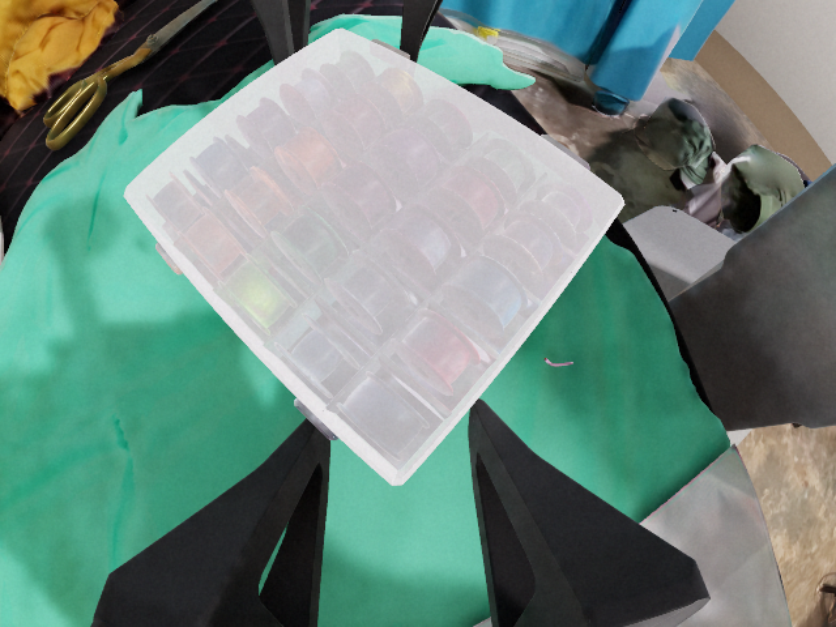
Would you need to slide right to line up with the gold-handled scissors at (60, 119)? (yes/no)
no
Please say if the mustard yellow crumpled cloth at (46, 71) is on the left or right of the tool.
That's left.
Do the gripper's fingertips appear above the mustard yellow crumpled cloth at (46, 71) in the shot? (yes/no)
No.
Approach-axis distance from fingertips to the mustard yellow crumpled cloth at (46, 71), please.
It's 23.7 centimeters.
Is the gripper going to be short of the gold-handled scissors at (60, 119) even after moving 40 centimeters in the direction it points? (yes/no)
no
